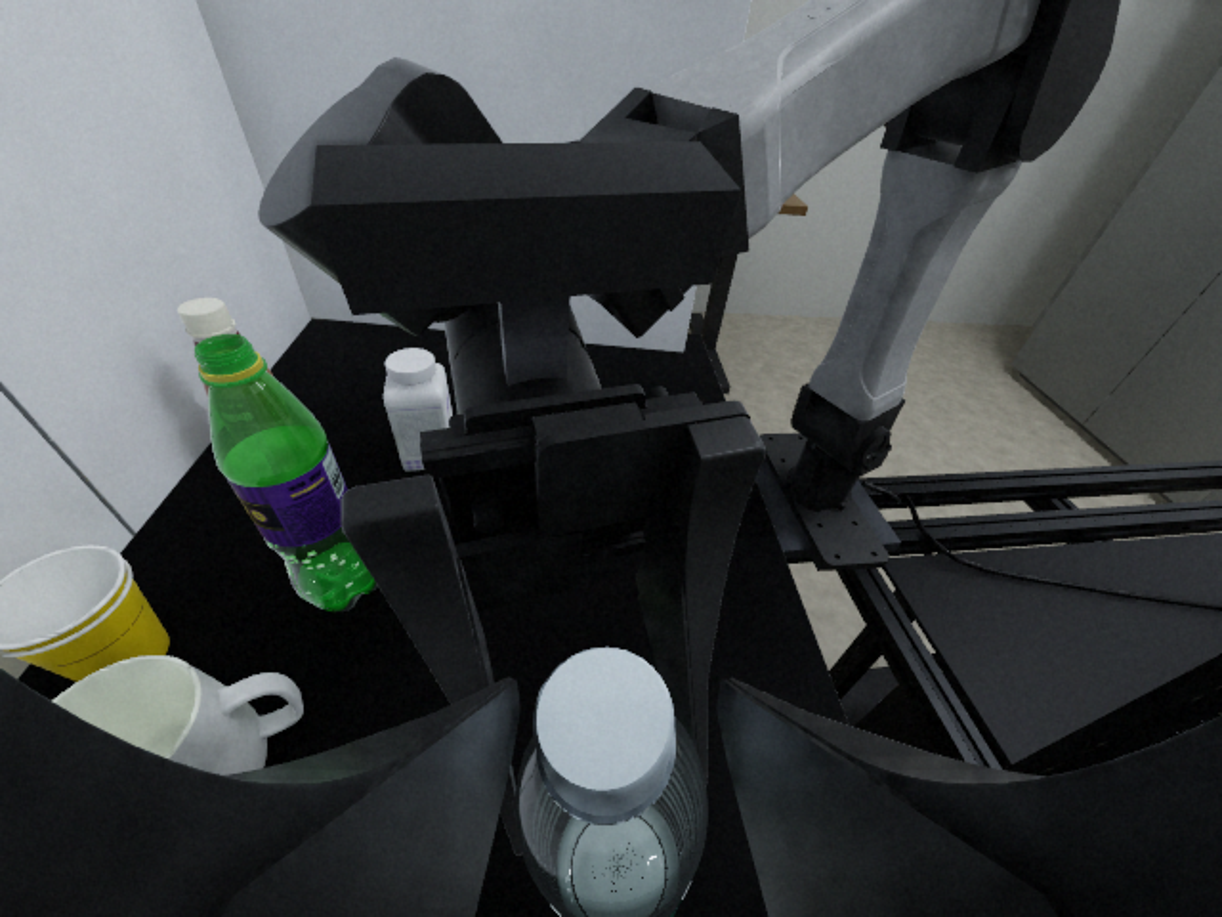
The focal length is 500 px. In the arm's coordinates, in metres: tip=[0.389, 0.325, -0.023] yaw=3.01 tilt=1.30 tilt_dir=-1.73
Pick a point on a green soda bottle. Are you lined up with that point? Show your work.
Green soda bottle: at (302, 470)
Going straight down, the gripper lands at: (609, 742)
Error right in the image ≈ -0.190 m
Error up in the image ≈ 0.179 m
Image right, in the arm's axes = (cos(yaw), sin(yaw)) = (cos(3.01), sin(3.01)) = (-0.991, 0.131)
Image up, in the arm's axes = (-sin(yaw), cos(yaw)) = (-0.131, -0.991)
Move = error right · image right + error up · image up = -0.190 · (-0.991, 0.131) + 0.179 · (-0.131, -0.991) = (0.165, -0.202) m
Target = tip + move = (0.389, 0.325) + (0.165, -0.202) = (0.554, 0.123) m
Distance to move = √(0.165² + (-0.202)²) = 0.261 m
Lined up (within 0.02 m)? 0.261 ≥ 0.02, so no
